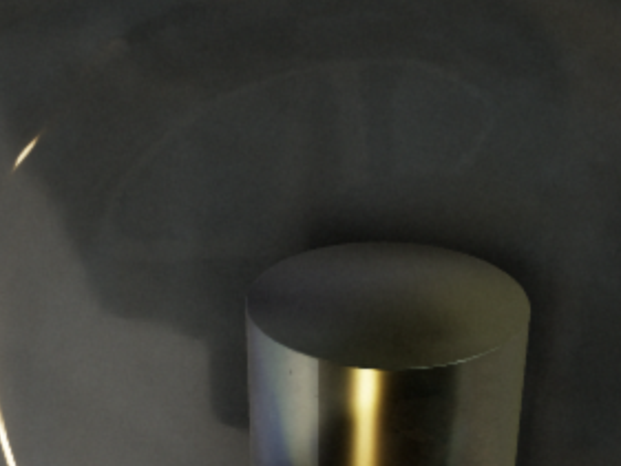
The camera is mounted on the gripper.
[INFO] depth of point (259, 257): 4.6in
[INFO] 3D dist point (166, 210) to point (533, 363): 2.1in
[INFO] point (518, 23) observed depth: 3.7in
[INFO] depth reading for point (617, 405): 4.2in
